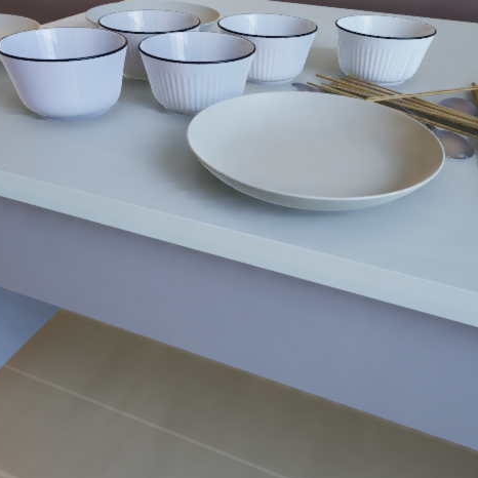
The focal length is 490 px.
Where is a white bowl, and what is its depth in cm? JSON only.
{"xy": [79, 88], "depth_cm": 42.8}
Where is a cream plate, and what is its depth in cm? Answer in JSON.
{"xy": [383, 167], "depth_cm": 38.5}
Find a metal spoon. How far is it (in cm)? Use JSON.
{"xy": [454, 103], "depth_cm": 50.0}
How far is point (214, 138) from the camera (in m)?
0.402
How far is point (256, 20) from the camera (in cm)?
59.6
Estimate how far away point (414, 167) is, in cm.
37.0
